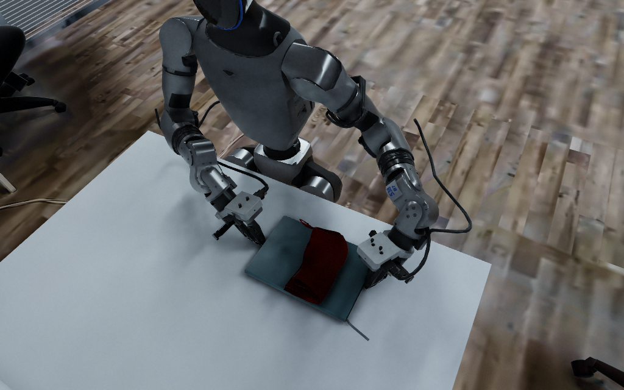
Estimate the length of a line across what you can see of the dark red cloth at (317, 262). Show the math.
Physical size ~ 14.0 cm
Edge pixels: (308, 302), (325, 229)
Apparent size = sqrt((325 - 308)**2 + (302 - 229)**2) = 75 px
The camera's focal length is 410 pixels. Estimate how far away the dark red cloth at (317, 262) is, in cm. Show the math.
Depth = focal length * physical size / apparent size = 410 * 14.0 / 75 = 76.5 cm
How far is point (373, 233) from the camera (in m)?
0.78
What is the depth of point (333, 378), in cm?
68.1
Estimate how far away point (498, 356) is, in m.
1.41
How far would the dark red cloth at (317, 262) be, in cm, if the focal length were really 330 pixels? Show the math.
Depth = focal length * physical size / apparent size = 330 * 14.0 / 75 = 61.6 cm
